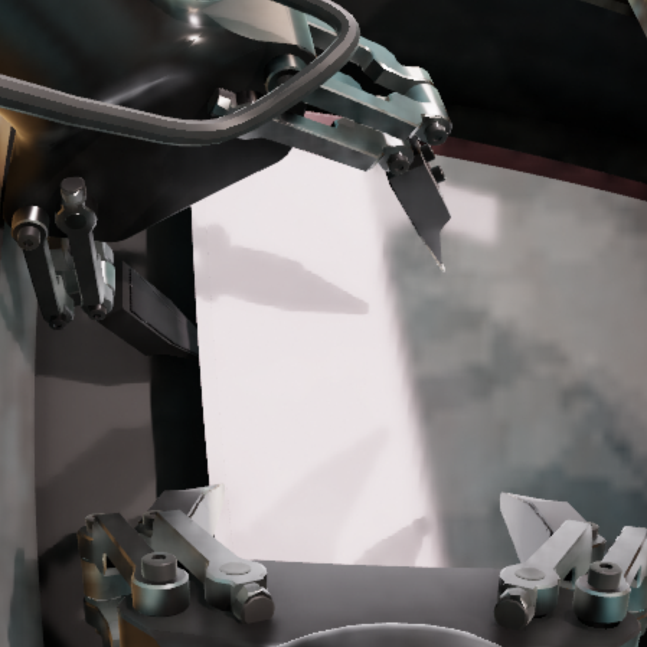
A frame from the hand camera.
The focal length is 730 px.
1. For my depth test, please say which of pixel (405, 208) and pixel (87, 487) is the farther object.
Pixel (87, 487).
2. What's the camera-distance offset of pixel (394, 510) beyond pixel (32, 235)? Use cm.
About 7.2 cm.
3. What depth does the camera see pixel (535, 567) at? Use cm.
About 12.2 cm.
4. Are the camera and pixel (121, 401) less than 20 cm apart? Return a boolean.
False
5. Depth reading at pixel (631, 327)? Use cm.
About 33.5 cm.
